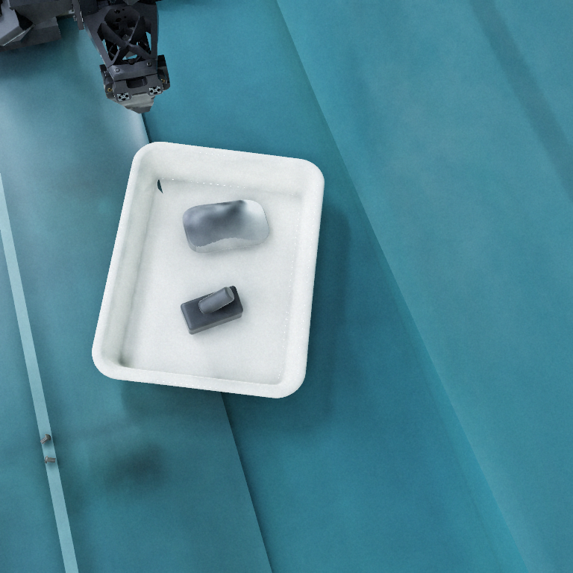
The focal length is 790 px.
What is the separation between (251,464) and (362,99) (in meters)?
0.426

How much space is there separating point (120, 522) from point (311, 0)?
657mm

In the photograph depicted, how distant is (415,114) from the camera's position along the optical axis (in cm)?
77.7

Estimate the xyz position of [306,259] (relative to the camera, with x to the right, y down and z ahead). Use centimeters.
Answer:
(2.2, -3.0, 88.1)

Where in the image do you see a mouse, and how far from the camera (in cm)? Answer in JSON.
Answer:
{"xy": [207, 229], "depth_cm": 89.7}

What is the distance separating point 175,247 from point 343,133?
0.250 metres

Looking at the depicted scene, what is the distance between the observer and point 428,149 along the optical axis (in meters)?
0.766

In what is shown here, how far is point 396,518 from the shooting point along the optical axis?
0.815 meters

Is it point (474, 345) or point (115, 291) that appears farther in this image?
point (115, 291)

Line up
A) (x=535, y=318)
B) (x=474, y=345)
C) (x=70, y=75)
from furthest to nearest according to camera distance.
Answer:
(x=70, y=75) → (x=474, y=345) → (x=535, y=318)

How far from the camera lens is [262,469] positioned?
0.828m

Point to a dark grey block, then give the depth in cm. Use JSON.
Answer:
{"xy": [221, 306], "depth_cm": 86.3}

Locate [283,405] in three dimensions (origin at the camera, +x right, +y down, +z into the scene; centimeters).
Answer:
(-0.3, 12.9, 85.7)

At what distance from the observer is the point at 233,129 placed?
0.999 m

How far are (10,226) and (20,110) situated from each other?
0.540 feet

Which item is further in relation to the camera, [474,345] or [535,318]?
[474,345]

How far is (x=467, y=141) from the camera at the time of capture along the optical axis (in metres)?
0.681

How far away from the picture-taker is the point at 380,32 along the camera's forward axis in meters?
0.809

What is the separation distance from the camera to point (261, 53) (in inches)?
41.38
